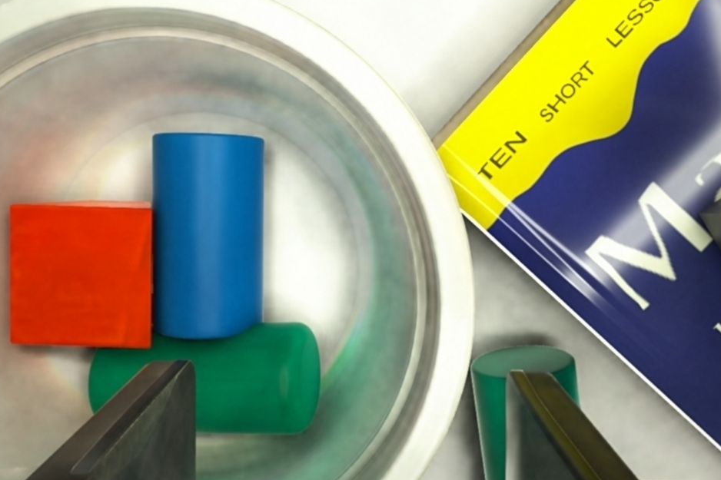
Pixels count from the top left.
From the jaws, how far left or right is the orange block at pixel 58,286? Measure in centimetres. 8.3 to the left
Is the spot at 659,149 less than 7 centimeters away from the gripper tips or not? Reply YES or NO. NO.
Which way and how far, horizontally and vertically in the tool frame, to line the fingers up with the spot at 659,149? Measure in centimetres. 7.7 to the right; 4.1 up
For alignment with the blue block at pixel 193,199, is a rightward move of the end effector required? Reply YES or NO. NO.
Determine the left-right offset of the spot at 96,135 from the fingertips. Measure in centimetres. 8.1 to the left
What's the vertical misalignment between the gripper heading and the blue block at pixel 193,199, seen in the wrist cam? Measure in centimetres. 2.7 up
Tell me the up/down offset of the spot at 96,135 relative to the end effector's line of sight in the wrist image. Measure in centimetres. 4.5 up
